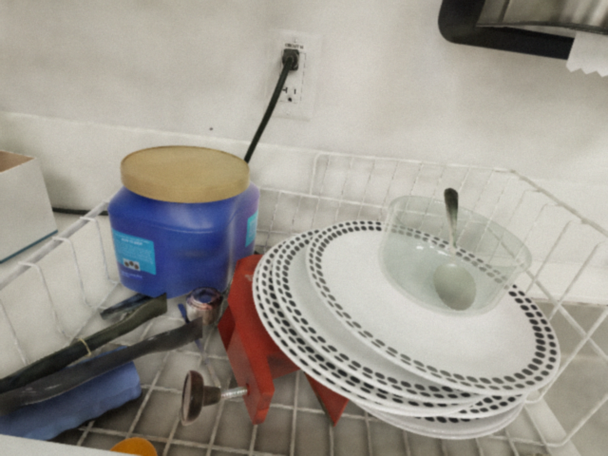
<question>Which is the far one, the dinner plate at (411, 429) or the surface at (49, 237)?</question>
<answer>The surface at (49, 237)</answer>
<question>Which is the far one, the glass bowl at (466, 289) or the surface at (72, 210)?</question>
<answer>The surface at (72, 210)</answer>
<question>Which is the far one, the surface at (2, 387) or the dish rack at (605, 358)?</question>
<answer>The dish rack at (605, 358)</answer>
<question>Determine the additional camera distance of the surface at (159, 369) over the surface at (346, 325).</question>
<answer>Roughly 0.064 metres</answer>
<question>Compute the norm of the vector from the dinner plate at (411, 429) to the dish rack at (605, 358).</question>
<answer>Roughly 0.194 metres</answer>
<question>How far away from the viewer does the surface at (313, 341) sit?</question>
<answer>Roughly 0.281 metres</answer>
